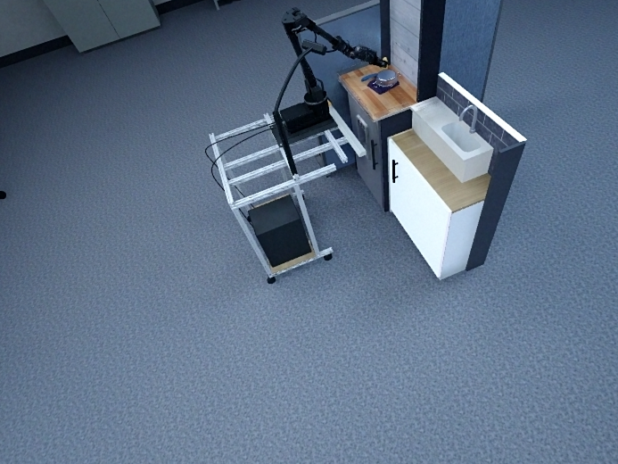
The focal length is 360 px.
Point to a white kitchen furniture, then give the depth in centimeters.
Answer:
(414,188), 147.5 centimeters

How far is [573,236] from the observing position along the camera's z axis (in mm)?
1627

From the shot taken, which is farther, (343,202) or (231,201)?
(343,202)

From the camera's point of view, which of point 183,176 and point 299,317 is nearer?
point 299,317

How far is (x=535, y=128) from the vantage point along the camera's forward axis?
208.3 centimetres

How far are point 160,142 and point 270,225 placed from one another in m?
1.632

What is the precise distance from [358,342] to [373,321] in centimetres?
11.3

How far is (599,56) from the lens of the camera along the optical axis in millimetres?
2361

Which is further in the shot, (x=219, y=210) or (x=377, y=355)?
(x=219, y=210)

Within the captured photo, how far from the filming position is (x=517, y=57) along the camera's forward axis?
2527 millimetres

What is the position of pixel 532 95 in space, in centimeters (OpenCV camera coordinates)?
(141.4, -85.8, 225.5)

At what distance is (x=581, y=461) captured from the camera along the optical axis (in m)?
1.147

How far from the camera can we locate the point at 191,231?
211.7cm

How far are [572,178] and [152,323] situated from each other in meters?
2.228

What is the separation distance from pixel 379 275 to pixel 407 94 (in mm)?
809

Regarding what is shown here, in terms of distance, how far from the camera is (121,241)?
7.150ft

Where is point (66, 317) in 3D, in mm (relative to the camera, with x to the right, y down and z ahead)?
(-1253, 441, 1920)

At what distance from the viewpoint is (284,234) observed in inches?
62.69
